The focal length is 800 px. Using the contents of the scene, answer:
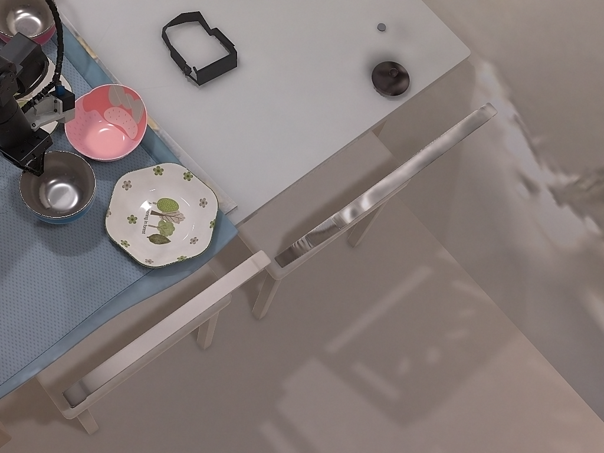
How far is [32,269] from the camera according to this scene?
133.0cm

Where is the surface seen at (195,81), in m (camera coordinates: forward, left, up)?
(1.503, 0.201, 0.275)

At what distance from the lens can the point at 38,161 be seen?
1.286 metres

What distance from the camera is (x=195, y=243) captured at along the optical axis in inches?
54.24

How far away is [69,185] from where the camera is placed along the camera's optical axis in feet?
4.388

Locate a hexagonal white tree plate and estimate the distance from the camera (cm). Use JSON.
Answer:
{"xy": [146, 199], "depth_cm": 140.3}

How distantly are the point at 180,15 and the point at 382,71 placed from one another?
1.342 feet

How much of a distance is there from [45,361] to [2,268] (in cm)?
17.6

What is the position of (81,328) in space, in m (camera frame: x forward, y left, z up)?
(1.307, 0.362, -0.167)

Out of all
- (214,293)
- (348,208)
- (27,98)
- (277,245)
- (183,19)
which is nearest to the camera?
(214,293)

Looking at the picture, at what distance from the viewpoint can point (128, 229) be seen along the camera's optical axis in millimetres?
1376

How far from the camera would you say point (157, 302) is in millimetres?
1636

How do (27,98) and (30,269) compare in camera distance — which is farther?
(27,98)

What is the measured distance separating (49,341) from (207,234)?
312 mm

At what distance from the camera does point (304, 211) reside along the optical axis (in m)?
1.764

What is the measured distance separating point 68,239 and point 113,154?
175 mm

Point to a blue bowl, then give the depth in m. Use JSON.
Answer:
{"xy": [58, 197], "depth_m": 1.327}

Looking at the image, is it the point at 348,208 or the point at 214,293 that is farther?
the point at 348,208

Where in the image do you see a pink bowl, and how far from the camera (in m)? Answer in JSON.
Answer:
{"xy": [112, 112], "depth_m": 1.435}

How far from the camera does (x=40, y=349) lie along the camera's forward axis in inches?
50.63
